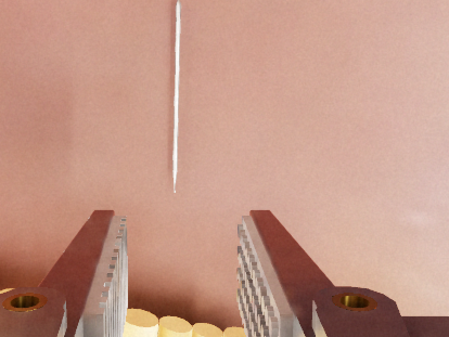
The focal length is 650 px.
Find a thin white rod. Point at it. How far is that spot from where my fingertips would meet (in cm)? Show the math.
Where the fingertips would meet: at (182, 262), depth ≈ 14.9 cm
Thin white rod: at (178, 60), depth ≈ 19.5 cm
Forward = object depth − fingertip depth = 19.5 − 14.9 = 4.6 cm
Right of the fingertips ≈ 0.0 cm
Down from the fingertips ≈ -5.2 cm
Straight-line distance = √(forward² + right² + down²) = √(4.6² + 0.0² + (-5.2)²) = 6.9 cm
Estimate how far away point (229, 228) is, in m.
0.207
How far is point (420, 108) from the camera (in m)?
0.200
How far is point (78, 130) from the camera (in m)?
0.201
